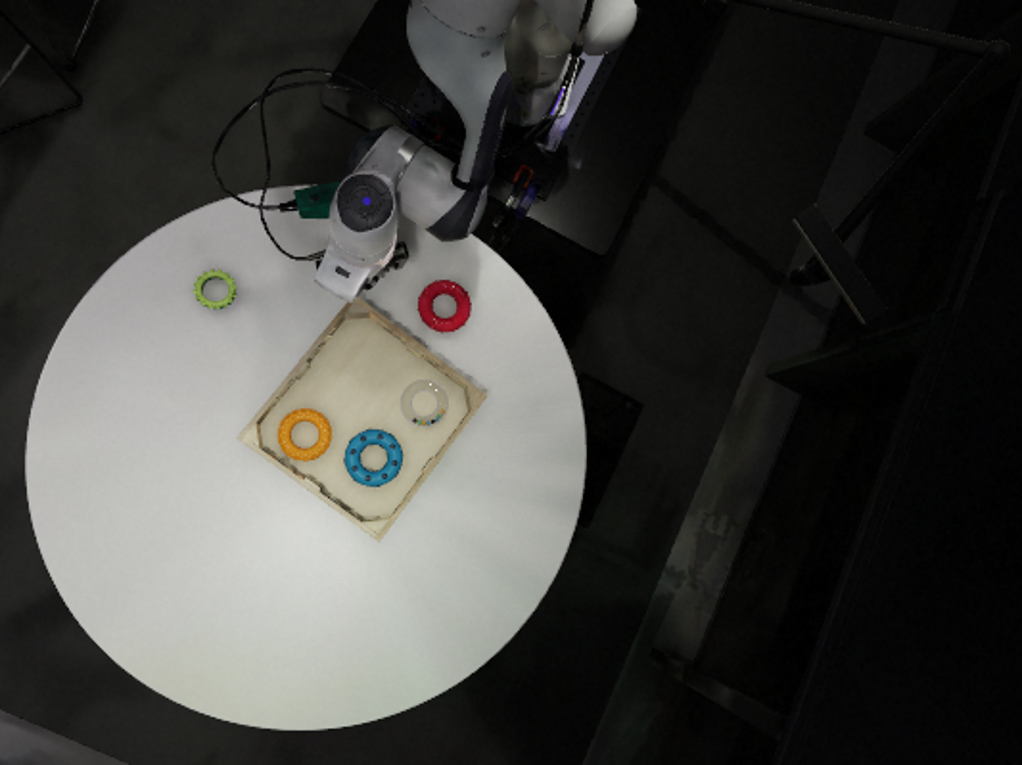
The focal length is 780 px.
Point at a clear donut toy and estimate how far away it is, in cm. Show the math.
Location: (411, 417)
Edge pixels: (424, 379), (424, 427)
Span in the image = 427 − 379 = 48 px
Real span ≈ 8.2 cm
Distance from the camera = focal length × real span ÷ span in the image = 780 × 8.2 ÷ 48 = 133.2 cm
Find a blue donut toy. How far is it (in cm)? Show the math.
Location: (390, 466)
Edge pixels: (345, 458), (402, 458)
Span in the image = 402 − 345 = 57 px
Real span ≈ 9.4 cm
Distance from the camera = focal length × real span ÷ span in the image = 780 × 9.4 ÷ 57 = 128.6 cm
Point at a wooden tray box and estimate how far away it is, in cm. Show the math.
Location: (363, 395)
Edge pixels: (307, 490), (418, 343)
Span in the image = √((418 − 307)² + (490 − 343)²) = 184 px
Real span ≈ 30.0 cm
Distance from the camera = focal length × real span ÷ span in the image = 780 × 30.0 ÷ 184 = 127.2 cm
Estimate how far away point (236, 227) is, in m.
1.33
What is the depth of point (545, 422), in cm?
140.1
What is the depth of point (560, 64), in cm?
128.9
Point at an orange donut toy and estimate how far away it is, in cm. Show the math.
Location: (325, 436)
Edge pixels: (304, 408), (304, 462)
Span in the image = 462 − 408 = 54 px
Real span ≈ 8.8 cm
Distance from the camera = focal length × real span ÷ span in the image = 780 × 8.8 ÷ 54 = 127.1 cm
